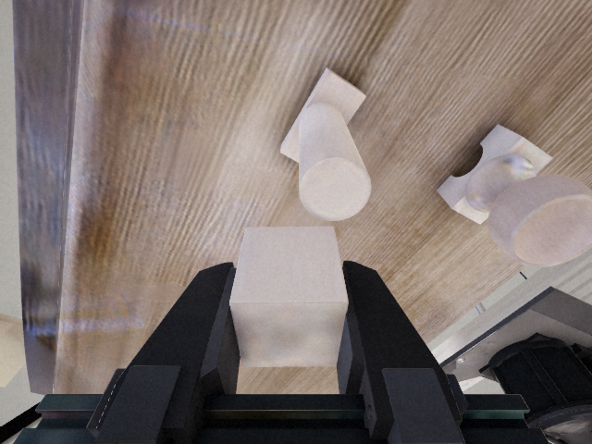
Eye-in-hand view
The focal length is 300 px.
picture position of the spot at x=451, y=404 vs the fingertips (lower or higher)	lower
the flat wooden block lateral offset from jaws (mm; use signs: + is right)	+34
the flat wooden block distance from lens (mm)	185
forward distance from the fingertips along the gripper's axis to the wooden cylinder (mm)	41
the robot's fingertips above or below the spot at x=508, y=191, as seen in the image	below
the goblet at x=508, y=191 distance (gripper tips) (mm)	141
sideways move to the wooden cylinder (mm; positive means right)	+15
